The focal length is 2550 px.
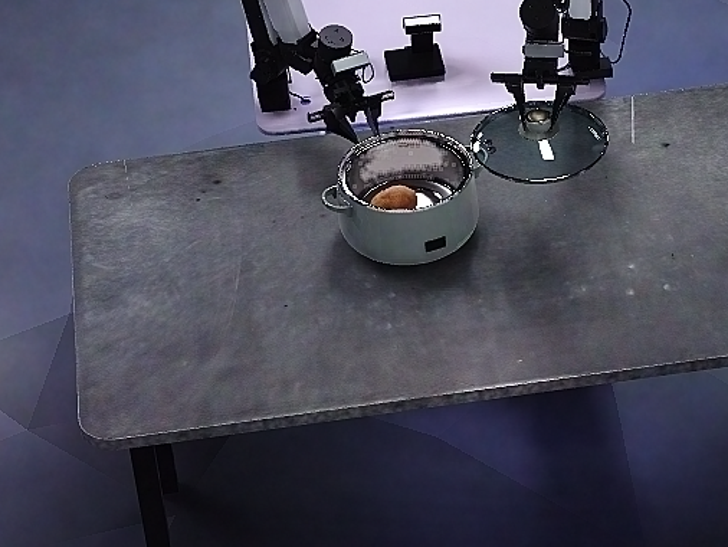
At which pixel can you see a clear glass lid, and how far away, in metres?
(583,136), 4.341 metres

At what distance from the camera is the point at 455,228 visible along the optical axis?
439.5 centimetres

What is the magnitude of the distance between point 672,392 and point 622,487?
11.88 inches

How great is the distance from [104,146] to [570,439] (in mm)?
1530

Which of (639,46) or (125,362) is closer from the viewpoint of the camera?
(125,362)

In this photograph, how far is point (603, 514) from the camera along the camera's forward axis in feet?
16.362

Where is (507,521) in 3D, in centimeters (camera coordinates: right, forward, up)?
(28.1, 499.2, -48.7)

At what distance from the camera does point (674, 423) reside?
5.176 metres

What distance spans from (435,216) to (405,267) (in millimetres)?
127

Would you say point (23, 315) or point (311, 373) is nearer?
point (311, 373)

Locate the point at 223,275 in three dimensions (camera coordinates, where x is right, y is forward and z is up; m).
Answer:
(-0.245, 4.454, -0.004)

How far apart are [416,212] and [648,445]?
103.2cm

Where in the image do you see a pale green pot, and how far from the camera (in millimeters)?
(445, 174), 4523 millimeters

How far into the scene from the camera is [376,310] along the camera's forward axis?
4.349 meters

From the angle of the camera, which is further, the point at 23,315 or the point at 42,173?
the point at 42,173

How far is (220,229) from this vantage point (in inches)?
179.46

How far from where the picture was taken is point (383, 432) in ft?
17.132

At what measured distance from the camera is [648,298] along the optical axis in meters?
4.319

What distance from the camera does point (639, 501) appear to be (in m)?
5.008
